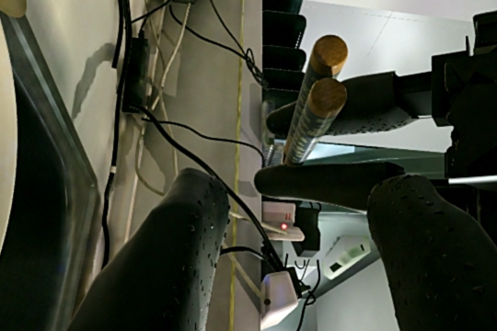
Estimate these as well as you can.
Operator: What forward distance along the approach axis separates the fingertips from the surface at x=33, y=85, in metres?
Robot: 0.251 metres
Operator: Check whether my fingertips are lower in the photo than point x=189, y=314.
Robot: No
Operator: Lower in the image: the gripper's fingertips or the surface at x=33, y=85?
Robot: The gripper's fingertips
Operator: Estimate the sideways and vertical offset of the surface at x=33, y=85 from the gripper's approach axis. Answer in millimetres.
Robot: Left 212 millimetres, down 68 millimetres
